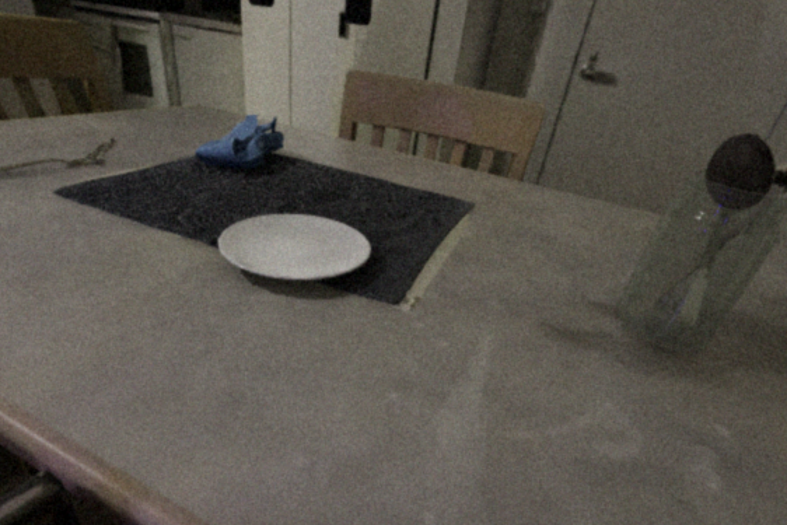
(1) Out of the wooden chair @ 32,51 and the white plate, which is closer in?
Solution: The white plate
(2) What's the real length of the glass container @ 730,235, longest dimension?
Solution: About 12.9 centimeters
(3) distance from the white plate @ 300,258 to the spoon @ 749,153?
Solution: About 34.8 centimeters
